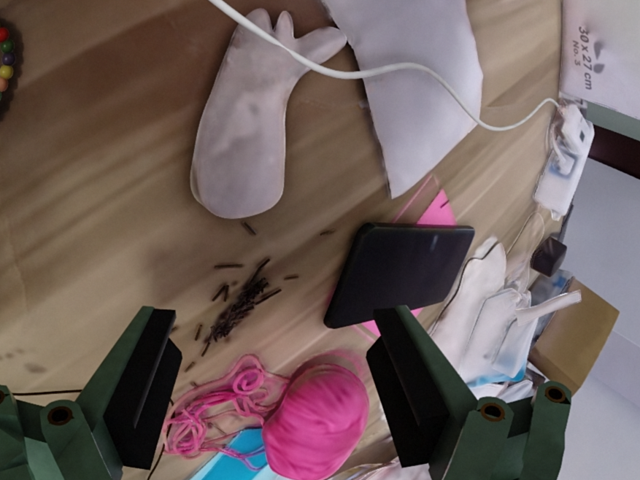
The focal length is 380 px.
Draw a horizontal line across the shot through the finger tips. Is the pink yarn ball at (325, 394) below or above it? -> below
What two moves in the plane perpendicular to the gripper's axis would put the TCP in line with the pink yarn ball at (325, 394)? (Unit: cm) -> 3.6 cm right, 11.1 cm down
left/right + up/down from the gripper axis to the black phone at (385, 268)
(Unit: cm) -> 8.0 cm right, 3.8 cm down
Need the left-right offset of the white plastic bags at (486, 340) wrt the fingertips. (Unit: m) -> 0.235 m right
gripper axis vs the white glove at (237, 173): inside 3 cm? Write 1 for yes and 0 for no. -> 0
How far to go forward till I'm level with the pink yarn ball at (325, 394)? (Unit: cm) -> 7.1 cm
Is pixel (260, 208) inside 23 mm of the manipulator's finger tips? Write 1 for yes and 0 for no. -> 0
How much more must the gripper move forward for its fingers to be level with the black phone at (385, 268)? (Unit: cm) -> 11.7 cm
